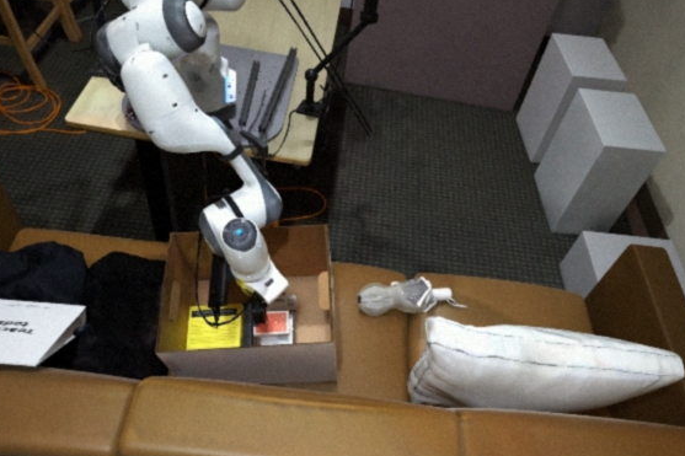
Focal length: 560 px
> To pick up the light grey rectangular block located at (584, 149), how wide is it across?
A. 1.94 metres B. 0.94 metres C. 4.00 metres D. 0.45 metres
D
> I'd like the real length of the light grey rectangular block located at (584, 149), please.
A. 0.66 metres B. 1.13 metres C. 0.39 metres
A
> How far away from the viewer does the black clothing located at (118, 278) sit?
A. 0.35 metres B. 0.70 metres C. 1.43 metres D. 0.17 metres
C
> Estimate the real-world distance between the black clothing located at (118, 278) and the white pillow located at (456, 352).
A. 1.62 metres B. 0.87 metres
B
